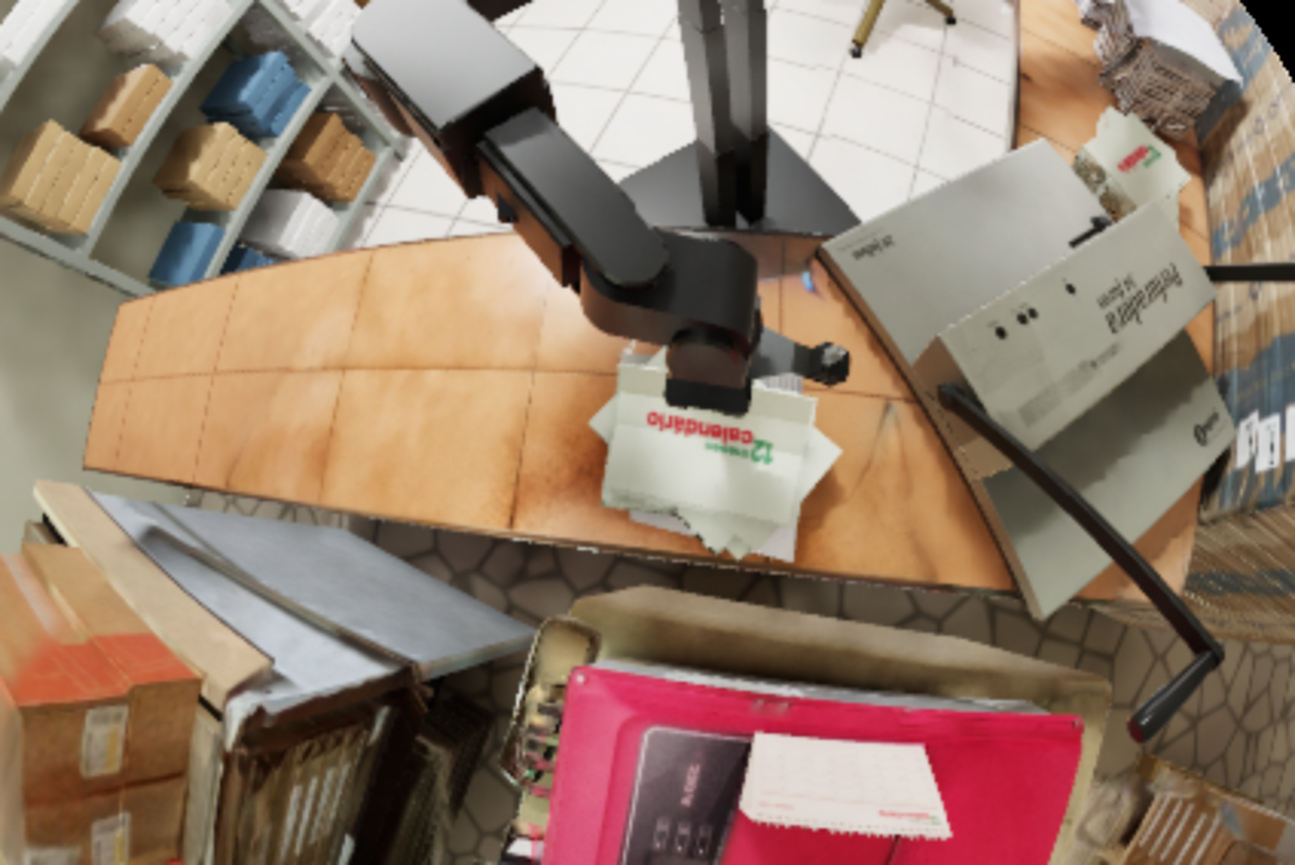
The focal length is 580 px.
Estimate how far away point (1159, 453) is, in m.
0.42
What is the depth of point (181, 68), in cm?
105.5
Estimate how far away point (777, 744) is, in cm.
53.6
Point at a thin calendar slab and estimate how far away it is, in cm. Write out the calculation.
Pixel: (655, 453)
Endpoints: (617, 422), (799, 461)
Size in the image = √((799 - 617)² + (461 - 422)²) = 186 px
Actual size ≈ 19.5 cm
Distance from the camera = focal length · actual size / size in the image = 580 · 19.5 / 186 = 60.8 cm
